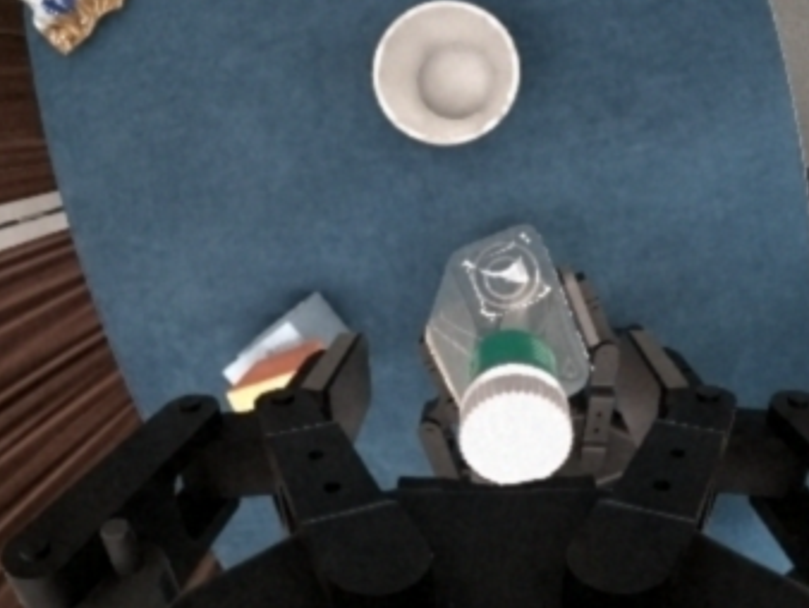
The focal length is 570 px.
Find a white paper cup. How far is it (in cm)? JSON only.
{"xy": [439, 65], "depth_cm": 36.1}
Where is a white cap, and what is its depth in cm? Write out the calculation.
Position in the image: (496, 417)
Edge pixels: (460, 428), (571, 428)
Size in pixels = 571 - 460 = 111 px
Real size ≈ 3.5 cm
Distance = focal length · real size / size in pixels = 570 · 3.5 / 111 = 18.0 cm
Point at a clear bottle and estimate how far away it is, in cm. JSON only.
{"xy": [479, 293], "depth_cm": 23.9}
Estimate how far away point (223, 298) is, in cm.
40.4
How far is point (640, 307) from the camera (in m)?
0.395
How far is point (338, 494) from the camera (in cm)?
6.9
